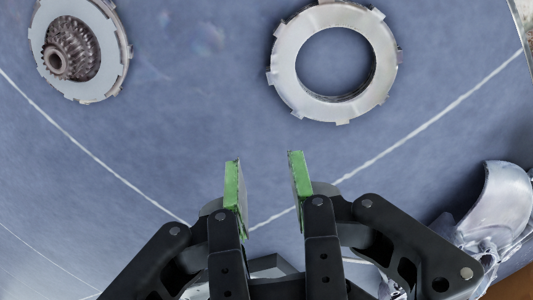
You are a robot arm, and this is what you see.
Determine whether the clutch plate at (x=293, y=90) is narrower than 130mm. Answer: yes
Find the depth of the single grey clutch ring at (x=37, y=34). Answer: Roughly 222mm.
So how far is the single grey clutch ring at (x=37, y=34) from the clutch plate at (x=293, y=90)? Answer: Looks like 233mm.
How far away does the clutch plate at (x=293, y=90) sit from the point where this was shot? Answer: Estimated at 233mm.
